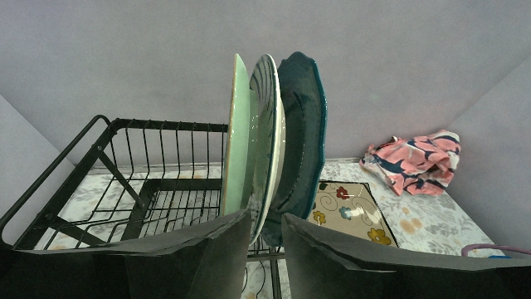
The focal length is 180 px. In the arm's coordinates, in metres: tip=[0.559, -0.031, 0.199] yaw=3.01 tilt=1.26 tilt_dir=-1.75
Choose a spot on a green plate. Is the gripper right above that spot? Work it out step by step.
Green plate: pixel (239, 158)
Where the gripper would land: (248, 256)
Offset right in the image ≈ -0.016 m
Offset up in the image ≈ 0.033 m
Image right, in the arm's axes = (cos(yaw), sin(yaw)) = (cos(3.01), sin(3.01)) = (-0.991, 0.131)
Image up, in the arm's axes = (-sin(yaw), cos(yaw)) = (-0.131, -0.991)
Move = offset right × image right + offset up × image up = -0.016 × (-0.991, 0.131) + 0.033 × (-0.131, -0.991) = (0.012, -0.035) m
Target = tip + move = (0.559, -0.031) + (0.012, -0.035) = (0.571, -0.066) m
Distance to move = √(0.012² + (-0.035)²) = 0.037 m
Lined up (within 0.02 m)? 0.037 ≥ 0.02, so no
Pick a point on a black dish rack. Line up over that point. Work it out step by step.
Black dish rack: pixel (46, 217)
Where the gripper would land: (248, 256)
Offset right in the image ≈ -0.202 m
Offset up in the image ≈ 0.029 m
Image right, in the arm's axes = (cos(yaw), sin(yaw)) = (cos(3.01), sin(3.01)) = (-0.991, 0.131)
Image up, in the arm's axes = (-sin(yaw), cos(yaw)) = (-0.131, -0.991)
Move = offset right × image right + offset up × image up = -0.202 × (-0.991, 0.131) + 0.029 × (-0.131, -0.991) = (0.196, -0.055) m
Target = tip + move = (0.559, -0.031) + (0.196, -0.055) = (0.755, -0.086) m
Distance to move = √(0.196² + (-0.055)²) = 0.204 m
Already lined up (within 0.02 m)? 0.204 ≥ 0.02, so no
